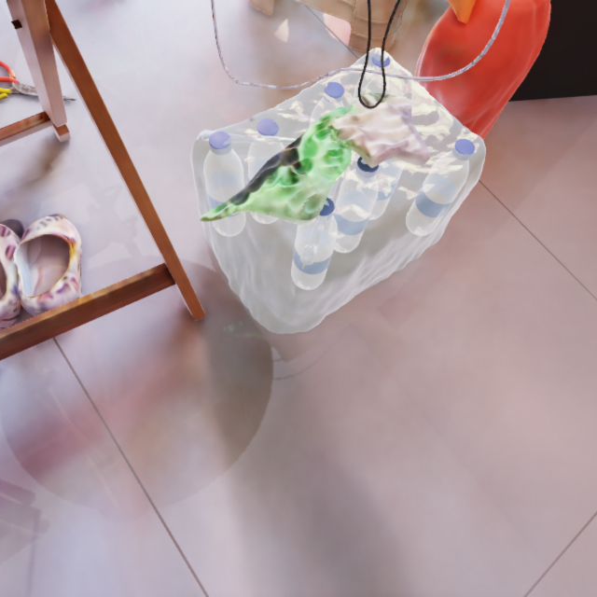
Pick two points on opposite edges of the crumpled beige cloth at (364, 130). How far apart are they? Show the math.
Real span: about 10.7 cm
Edges: (331, 132), (415, 129)
Apparent span = sqrt((415 - 331)^2 + (132 - 129)^2) = 84 px
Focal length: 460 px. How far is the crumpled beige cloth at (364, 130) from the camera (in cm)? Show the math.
Distance = focal length * real span / apparent span = 460 * 10.7 / 84 = 58.6 cm
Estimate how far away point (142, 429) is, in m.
0.62
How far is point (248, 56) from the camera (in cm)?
91.8
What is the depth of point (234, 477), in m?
0.61
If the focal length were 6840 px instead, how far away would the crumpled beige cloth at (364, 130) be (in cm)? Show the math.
Distance = focal length * real span / apparent span = 6840 * 10.7 / 84 = 871.3 cm
